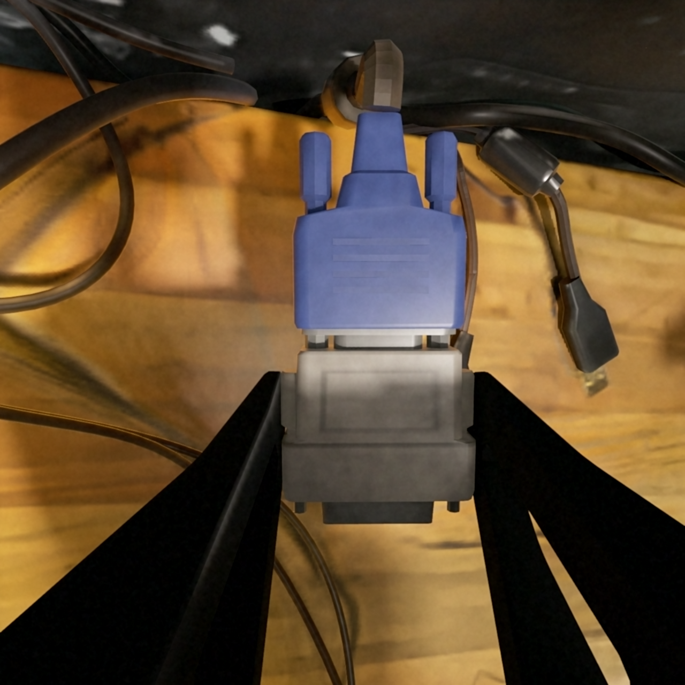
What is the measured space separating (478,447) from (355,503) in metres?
0.027

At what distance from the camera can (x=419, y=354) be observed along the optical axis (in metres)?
0.095

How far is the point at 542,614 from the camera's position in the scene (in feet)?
0.276

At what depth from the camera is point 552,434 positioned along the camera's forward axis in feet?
0.253

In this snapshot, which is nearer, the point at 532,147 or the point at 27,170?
the point at 27,170

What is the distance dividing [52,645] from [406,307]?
0.071 m

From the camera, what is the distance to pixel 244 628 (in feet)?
0.273

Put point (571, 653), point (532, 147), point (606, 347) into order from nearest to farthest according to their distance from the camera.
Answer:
point (571, 653) → point (532, 147) → point (606, 347)

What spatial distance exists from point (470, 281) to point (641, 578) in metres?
0.147

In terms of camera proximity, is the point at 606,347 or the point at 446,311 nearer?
the point at 446,311

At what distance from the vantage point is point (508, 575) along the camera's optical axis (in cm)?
8.7

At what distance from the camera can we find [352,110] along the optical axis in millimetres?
125

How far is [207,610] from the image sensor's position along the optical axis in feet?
0.178

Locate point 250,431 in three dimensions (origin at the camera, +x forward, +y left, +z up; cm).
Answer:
(7.8, 1.4, -1.4)

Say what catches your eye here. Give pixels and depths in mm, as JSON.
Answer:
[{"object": "black power cord", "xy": [487, 112], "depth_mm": 174}]

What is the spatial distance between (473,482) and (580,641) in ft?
0.100

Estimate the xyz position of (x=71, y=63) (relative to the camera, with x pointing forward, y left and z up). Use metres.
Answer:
(0.143, 0.078, 0.080)

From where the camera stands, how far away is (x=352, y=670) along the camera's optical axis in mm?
175
